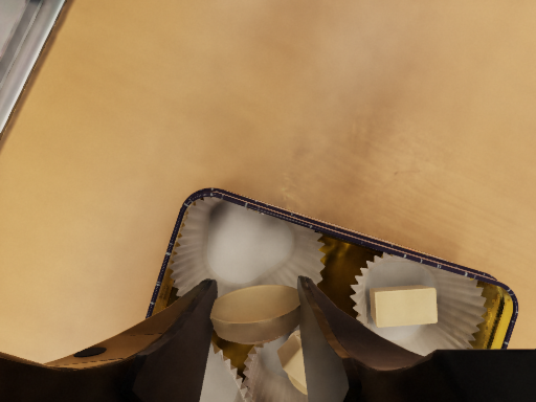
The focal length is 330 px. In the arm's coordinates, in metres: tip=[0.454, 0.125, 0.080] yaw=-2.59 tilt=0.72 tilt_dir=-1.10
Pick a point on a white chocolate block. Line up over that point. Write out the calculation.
White chocolate block: pixel (392, 307)
Where the gripper would land: (252, 246)
Error right in the image: about 0.081 m
Error up in the image: about -0.035 m
Image right, in the arm's axes = (cos(yaw), sin(yaw)) = (cos(-2.59), sin(-2.59)) = (-0.852, -0.524)
Image up, in the arm's axes = (-sin(yaw), cos(yaw)) = (0.524, -0.852)
Move = error right * image right + error up * image up = 0.081 * (-0.852, -0.524) + (-0.035) * (0.524, -0.852) = (-0.087, -0.013) m
Target = tip + move = (0.454, 0.125) + (-0.087, -0.013) = (0.367, 0.112) m
Length of the move = sqrt((-0.087)^2 + (-0.013)^2) = 0.088 m
Lined up to begin with (within 0.02 m)? 0.088 >= 0.02, so no
